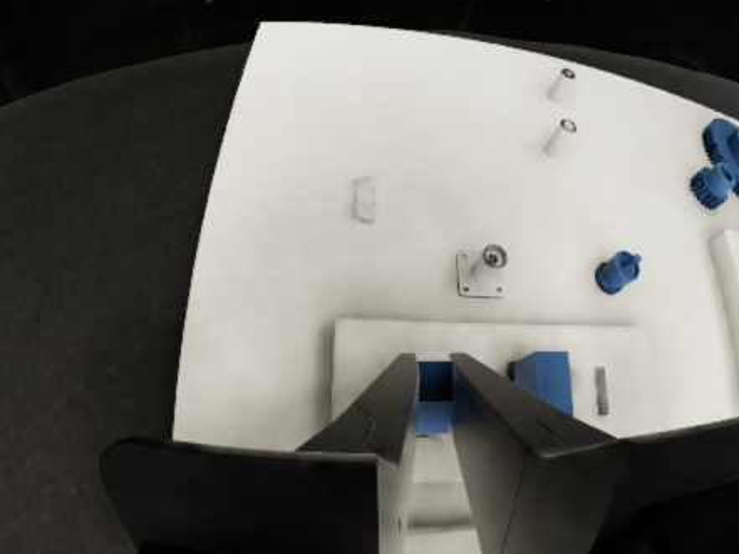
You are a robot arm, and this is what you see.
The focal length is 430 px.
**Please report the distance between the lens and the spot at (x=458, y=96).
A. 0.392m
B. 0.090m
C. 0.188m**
C

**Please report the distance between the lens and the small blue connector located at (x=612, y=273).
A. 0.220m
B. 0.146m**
B

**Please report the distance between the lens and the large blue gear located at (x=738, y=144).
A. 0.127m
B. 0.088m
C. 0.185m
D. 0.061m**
C

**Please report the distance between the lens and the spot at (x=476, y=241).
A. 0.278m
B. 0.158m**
B

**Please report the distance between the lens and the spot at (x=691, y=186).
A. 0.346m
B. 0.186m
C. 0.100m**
B

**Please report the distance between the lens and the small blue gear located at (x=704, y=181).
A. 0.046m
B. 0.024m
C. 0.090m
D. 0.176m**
D

